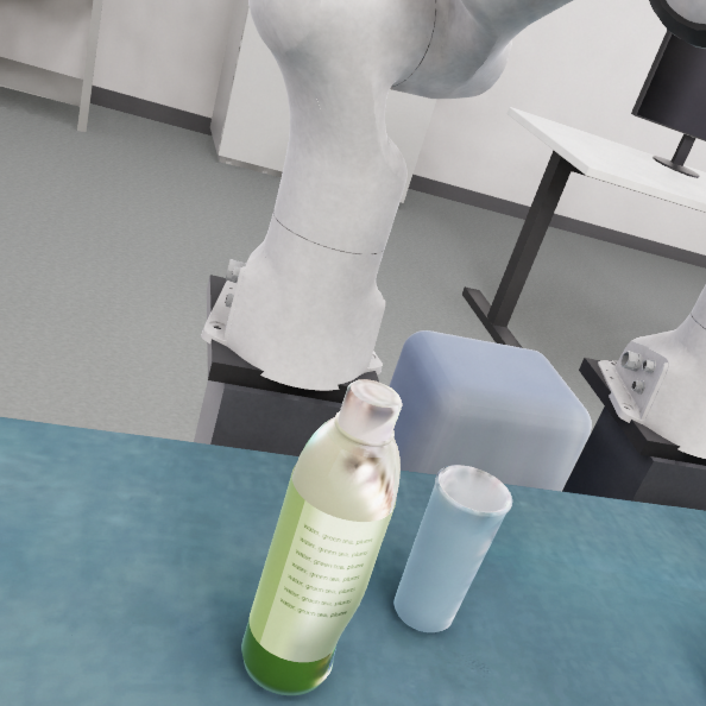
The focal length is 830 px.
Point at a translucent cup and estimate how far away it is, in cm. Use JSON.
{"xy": [435, 582], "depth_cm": 57.4}
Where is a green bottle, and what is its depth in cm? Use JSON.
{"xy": [363, 490], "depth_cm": 43.5}
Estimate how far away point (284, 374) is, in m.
0.801
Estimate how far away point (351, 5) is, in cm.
62.0
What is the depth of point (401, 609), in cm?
59.9
